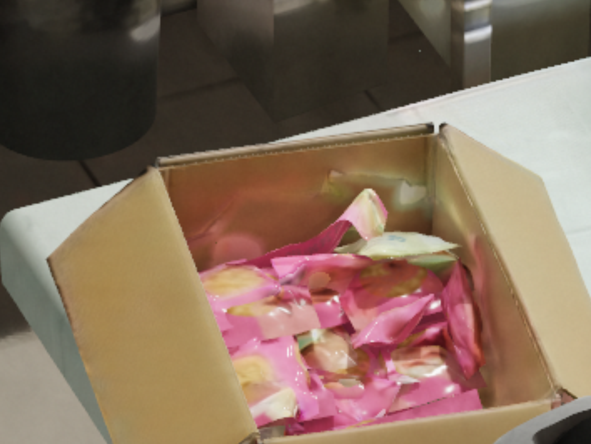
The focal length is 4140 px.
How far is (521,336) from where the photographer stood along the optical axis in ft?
12.07

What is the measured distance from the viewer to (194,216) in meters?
3.88

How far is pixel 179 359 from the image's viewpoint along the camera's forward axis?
364.3 cm

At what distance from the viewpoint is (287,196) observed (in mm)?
3890

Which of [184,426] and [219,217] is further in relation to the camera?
[219,217]

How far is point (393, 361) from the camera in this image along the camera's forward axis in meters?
3.82

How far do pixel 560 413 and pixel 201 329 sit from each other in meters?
0.69

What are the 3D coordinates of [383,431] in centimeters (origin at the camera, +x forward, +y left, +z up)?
(354.2, -7.5, -17.9)

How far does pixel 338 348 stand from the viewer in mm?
3824

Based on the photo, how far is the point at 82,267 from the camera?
3810 millimetres

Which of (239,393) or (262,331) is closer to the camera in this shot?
(239,393)

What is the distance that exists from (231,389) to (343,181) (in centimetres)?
37.9

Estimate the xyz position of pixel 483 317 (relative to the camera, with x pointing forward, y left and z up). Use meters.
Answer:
(3.806, -0.172, -0.088)

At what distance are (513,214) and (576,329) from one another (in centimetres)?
15.5

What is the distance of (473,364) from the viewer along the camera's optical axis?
3770 mm

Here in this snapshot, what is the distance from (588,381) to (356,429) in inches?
9.26
